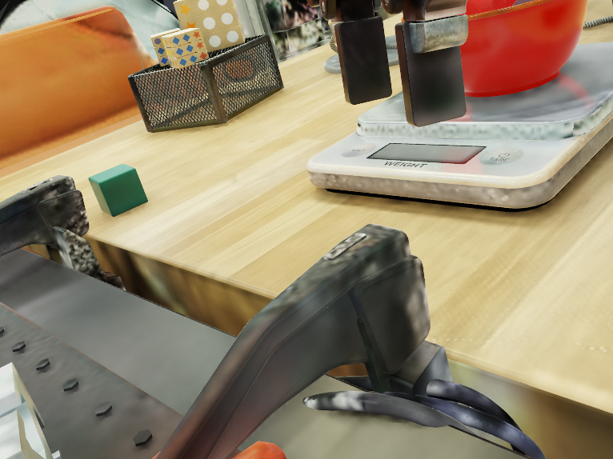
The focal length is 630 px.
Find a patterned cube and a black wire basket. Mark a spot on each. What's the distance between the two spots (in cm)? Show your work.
Patterned cube: pixel (187, 41), depth: about 56.9 cm
Black wire basket: pixel (162, 103), depth: about 61.1 cm
Gap across the image: about 6.2 cm
Depth gap = 61.1 - 56.9 = 4.2 cm
Total distance = sqrt(gap across the image^2 + depth gap^2) = sqrt(6.2^2 + 4.2^2) = 7.5 cm
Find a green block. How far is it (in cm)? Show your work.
Location: (122, 186)
Edges: (96, 198), (140, 181)
Apparent size = sqrt((140 - 96)^2 + (198 - 181)^2) = 47 px
Actual size: about 3.3 cm
Depth = focal length * actual size / apparent size = 630 * 3.3 / 47 = 44.2 cm
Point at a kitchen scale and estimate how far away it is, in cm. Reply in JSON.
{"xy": [590, 107], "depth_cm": 30.8}
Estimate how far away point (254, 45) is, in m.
0.632
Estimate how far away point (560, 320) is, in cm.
20.6
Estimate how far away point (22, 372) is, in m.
0.233
